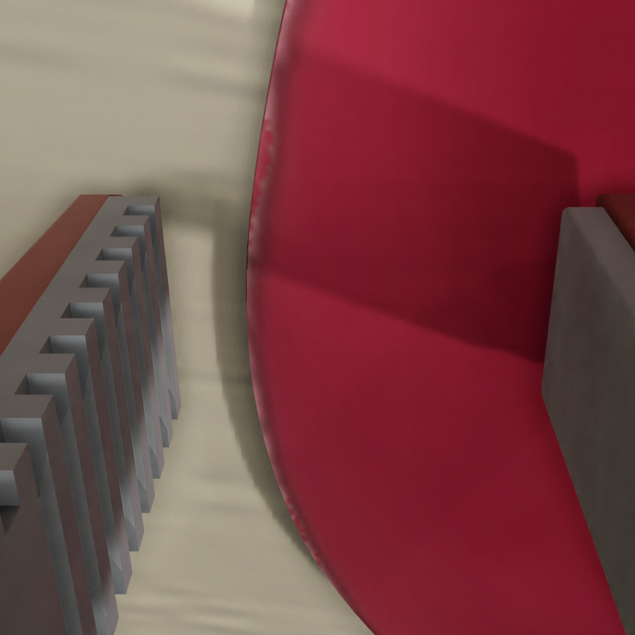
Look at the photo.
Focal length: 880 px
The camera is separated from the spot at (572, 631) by 9.6cm.
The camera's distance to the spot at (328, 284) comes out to 8.1cm.
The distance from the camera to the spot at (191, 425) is 9.5cm.
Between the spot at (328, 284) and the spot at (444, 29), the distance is 2.5cm.
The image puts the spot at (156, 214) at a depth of 6.8cm.
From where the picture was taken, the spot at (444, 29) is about 7.2cm away.
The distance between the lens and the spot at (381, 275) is 8.0cm.
